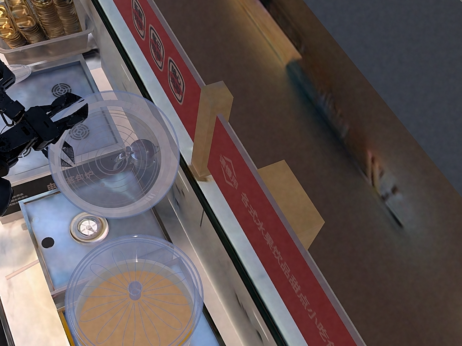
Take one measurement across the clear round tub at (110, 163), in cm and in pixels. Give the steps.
True size ~ 31.9 cm
Edges: (92, 215), (136, 94)
Size in pixels = sqrt((136 - 92)**2 + (215 - 94)**2) = 129 px
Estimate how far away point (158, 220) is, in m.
1.562
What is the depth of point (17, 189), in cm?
175.6
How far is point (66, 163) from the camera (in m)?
1.494
